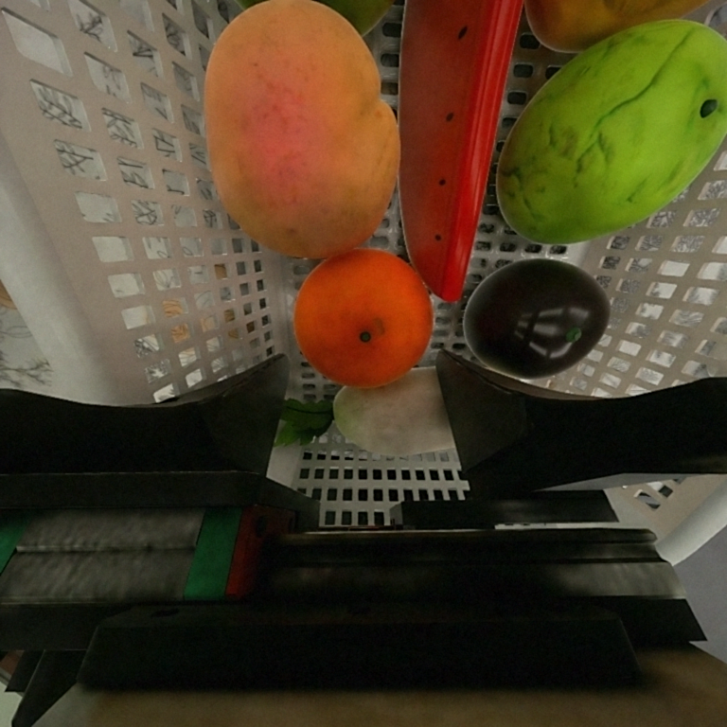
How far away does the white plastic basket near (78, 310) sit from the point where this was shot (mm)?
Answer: Approx. 69 millimeters
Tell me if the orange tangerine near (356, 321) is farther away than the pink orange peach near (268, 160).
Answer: Yep
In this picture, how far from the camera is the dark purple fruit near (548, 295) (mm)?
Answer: Approx. 109 millimeters
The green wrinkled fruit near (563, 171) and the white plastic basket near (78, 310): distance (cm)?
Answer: Approx. 16.4 centimeters
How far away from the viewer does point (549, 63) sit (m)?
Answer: Approx. 0.118 meters
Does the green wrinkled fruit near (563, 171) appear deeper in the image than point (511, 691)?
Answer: Yep
